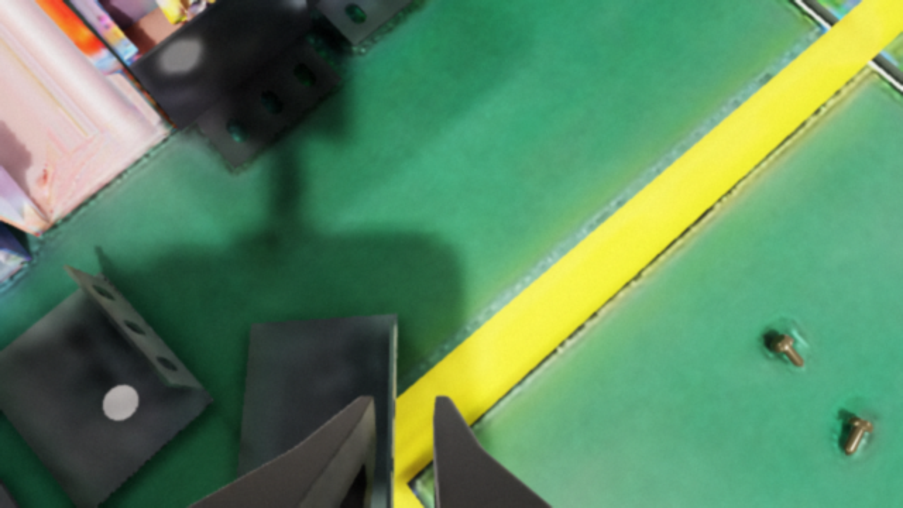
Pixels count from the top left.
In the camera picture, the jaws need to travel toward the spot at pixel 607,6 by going up.
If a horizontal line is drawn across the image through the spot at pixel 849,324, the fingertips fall below it.
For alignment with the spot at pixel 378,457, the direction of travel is left.
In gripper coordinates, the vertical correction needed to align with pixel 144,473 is 5.2 centimeters down.
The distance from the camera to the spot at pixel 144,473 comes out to 18.5 centimeters.
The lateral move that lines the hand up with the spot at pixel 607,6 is 7.4 centimeters right.
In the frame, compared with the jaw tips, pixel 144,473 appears lower.
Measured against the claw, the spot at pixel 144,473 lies left.
